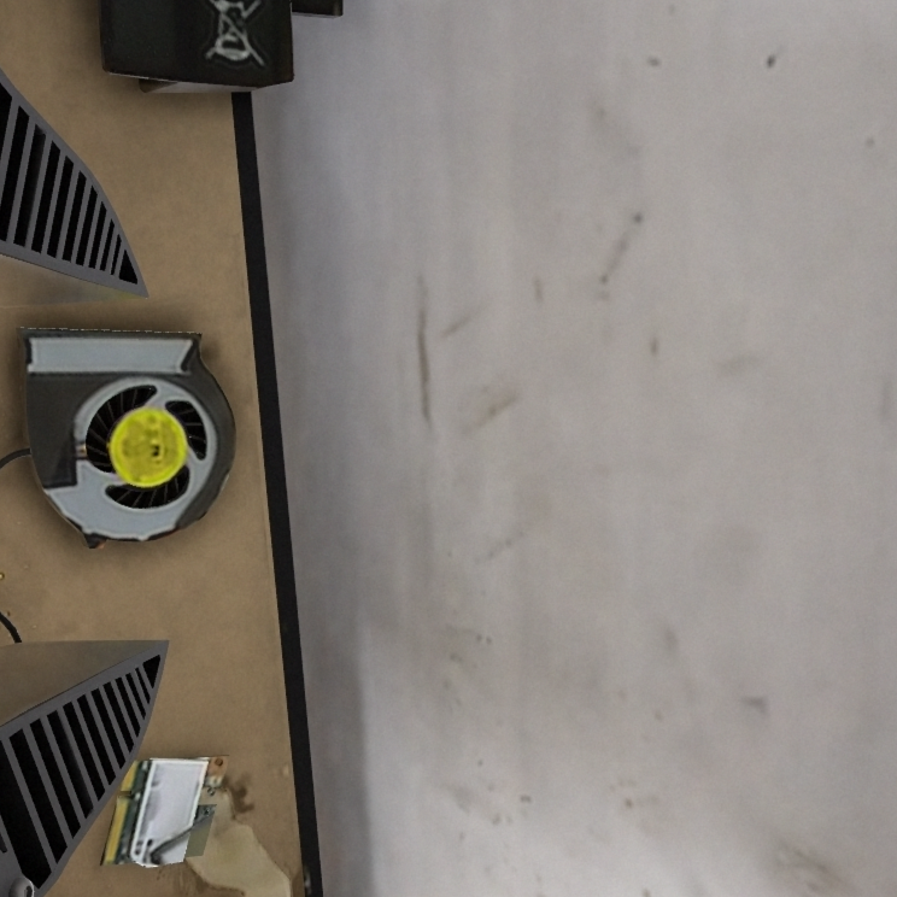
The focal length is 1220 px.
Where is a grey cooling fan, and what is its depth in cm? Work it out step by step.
Pixel: (111, 441)
Edge pixels: (87, 547), (93, 330)
Size in pixels = √((93 - 87)² + (547 - 330)²) = 217 px
Real size ≈ 4.8 cm
Depth = focal length · real size / size in pixels = 1220 · 4.8 / 217 = 27.0 cm
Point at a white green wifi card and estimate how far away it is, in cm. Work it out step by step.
Pixel: (164, 786)
Edge pixels: (149, 867), (178, 757)
Size in pixels = √((178 - 149)² + (867 - 757)²) = 114 px
Real size ≈ 2.8 cm
Depth = focal length · real size / size in pixels = 1220 · 2.8 / 114 = 30.0 cm
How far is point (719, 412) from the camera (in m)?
0.232
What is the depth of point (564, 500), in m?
0.269
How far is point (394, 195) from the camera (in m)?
0.298
